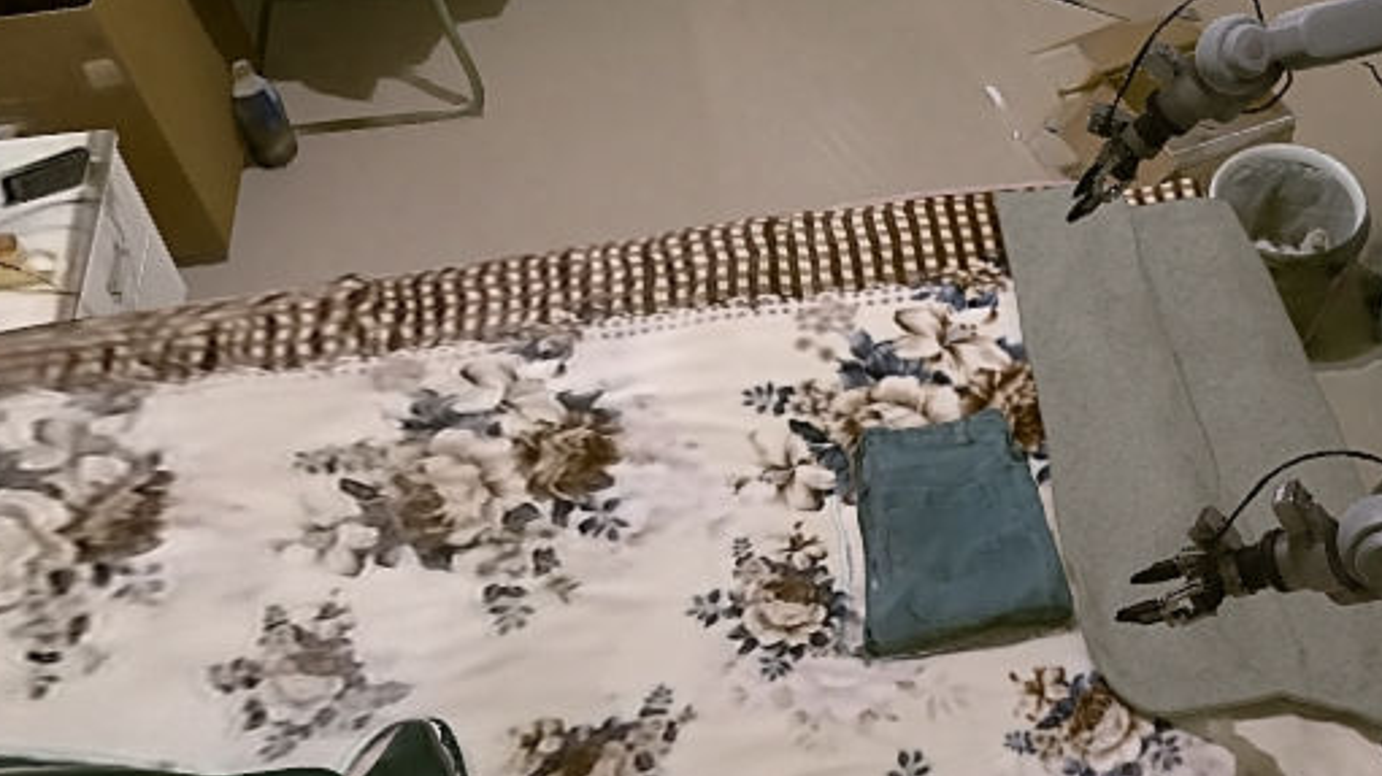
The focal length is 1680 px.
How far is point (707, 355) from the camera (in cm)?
233.4
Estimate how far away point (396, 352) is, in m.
2.384
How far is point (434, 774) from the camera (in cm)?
194.5
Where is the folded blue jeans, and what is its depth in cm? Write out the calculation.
Pixel: (1002, 579)
Edge pixels: (862, 545), (1046, 515)
Size in the image = sqrt((1046 - 862)**2 + (545 - 515)**2) = 186 px
Real size ~ 23.3 cm
Depth = focal length * real size / size in the image = 1680 * 23.3 / 186 = 210.5 cm
